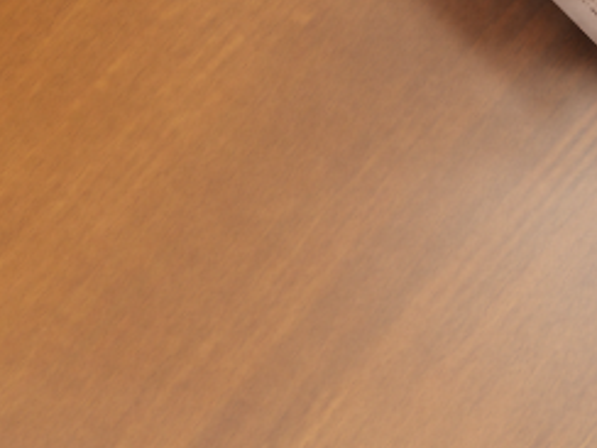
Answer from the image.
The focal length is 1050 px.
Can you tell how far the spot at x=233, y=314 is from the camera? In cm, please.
Around 21.8 cm.
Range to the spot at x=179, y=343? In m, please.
Around 0.216 m.
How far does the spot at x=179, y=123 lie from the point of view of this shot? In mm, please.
Around 223 mm.
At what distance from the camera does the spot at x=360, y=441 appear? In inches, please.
Around 8.5 in.
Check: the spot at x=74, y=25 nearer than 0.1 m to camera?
No.
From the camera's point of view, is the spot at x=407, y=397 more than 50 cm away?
No.
